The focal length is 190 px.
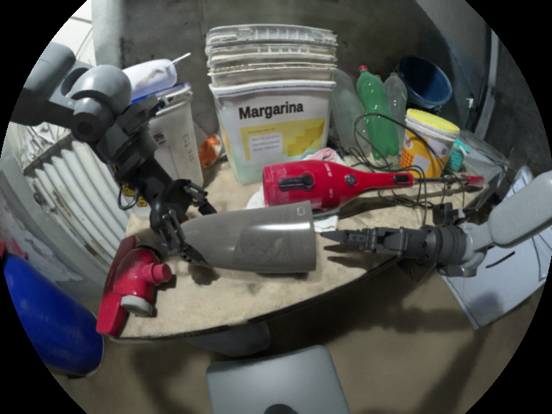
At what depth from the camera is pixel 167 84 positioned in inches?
11.94

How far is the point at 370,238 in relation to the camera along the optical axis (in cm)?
23.8

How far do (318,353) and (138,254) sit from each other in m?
0.799

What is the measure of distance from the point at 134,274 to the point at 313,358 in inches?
30.65

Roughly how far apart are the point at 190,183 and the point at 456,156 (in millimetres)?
861

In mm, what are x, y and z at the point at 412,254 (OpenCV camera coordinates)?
(217, 75, 246)

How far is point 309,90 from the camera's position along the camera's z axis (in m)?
0.372

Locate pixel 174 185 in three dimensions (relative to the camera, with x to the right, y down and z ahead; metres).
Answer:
(-0.144, -0.030, 0.247)

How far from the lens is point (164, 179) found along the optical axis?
0.219 meters

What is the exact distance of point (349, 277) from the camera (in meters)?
0.287

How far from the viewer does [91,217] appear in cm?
74.2

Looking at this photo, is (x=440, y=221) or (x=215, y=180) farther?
(x=215, y=180)

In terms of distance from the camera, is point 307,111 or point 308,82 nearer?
point 308,82

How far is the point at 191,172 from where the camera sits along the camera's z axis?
43.2cm

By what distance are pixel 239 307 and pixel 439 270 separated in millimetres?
364

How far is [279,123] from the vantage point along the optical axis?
0.407 m

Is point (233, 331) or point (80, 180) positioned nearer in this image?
point (233, 331)
